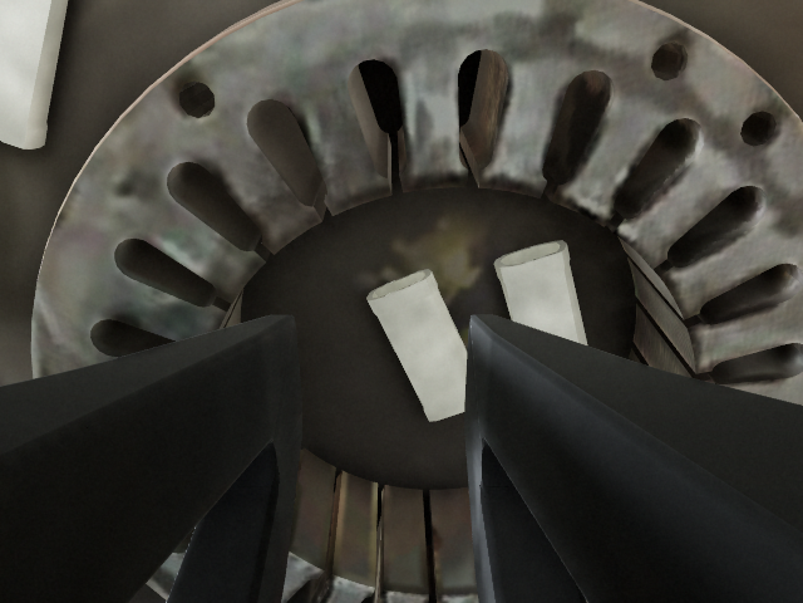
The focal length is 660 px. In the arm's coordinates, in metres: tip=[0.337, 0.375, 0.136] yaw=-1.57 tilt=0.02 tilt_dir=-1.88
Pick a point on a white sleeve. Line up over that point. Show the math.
White sleeve: at (441, 363)
Where the gripper would land: (386, 213)
Gap right in the image ≈ 0.010 m
Gap up in the image ≈ -0.028 m
Image right, in the arm's axes = (cos(yaw), sin(yaw)) = (cos(-1.57), sin(-1.57)) = (0.001, -1.000)
Image up, in the arm's axes = (-sin(yaw), cos(yaw)) = (1.000, 0.001)
Move = gap right * image right + gap up * image up = 0.010 * (0.001, -1.000) + (-0.028) * (1.000, 0.001) = (-0.028, -0.010) m
Target = tip + move = (0.337, 0.375) + (-0.028, -0.010) = (0.309, 0.365) m
Length of the move = sqrt((-0.028)^2 + (-0.010)^2) = 0.030 m
Lined up already (within 0.02 m)? 0.030 >= 0.02, so no
